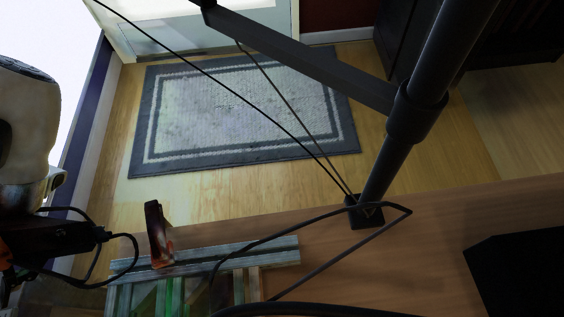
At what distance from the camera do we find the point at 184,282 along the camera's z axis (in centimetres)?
45.9

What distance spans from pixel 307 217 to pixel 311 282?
10.5 cm

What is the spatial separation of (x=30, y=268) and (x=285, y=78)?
5.063ft

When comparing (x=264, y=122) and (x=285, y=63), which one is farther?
(x=264, y=122)

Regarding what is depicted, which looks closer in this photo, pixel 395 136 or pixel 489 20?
pixel 395 136

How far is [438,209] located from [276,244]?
0.931 ft

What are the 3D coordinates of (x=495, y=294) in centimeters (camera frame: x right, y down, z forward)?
(29.0, 18.4, 41.7)

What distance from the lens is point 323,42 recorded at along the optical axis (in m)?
1.861

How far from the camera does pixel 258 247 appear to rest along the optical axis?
474 mm

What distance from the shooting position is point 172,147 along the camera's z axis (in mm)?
1551

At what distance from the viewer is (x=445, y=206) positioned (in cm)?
52.7

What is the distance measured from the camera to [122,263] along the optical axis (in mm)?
474

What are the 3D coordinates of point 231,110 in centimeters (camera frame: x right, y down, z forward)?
(-27.3, -25.8, 164.7)

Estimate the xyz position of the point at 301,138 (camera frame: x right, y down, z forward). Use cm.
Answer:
(9.8, -10.0, 153.3)

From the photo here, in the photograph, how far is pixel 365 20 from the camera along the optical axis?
1.771 metres

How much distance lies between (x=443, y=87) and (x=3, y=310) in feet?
2.252

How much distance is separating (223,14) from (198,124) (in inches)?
51.29

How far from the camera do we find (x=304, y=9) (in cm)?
167.7

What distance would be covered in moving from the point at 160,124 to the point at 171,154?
0.211 metres

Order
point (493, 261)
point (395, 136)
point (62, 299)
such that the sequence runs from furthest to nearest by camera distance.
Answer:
point (62, 299) → point (493, 261) → point (395, 136)

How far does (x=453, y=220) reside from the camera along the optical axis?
514 mm

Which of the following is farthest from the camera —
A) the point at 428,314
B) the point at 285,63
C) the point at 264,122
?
the point at 264,122

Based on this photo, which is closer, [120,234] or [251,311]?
[251,311]
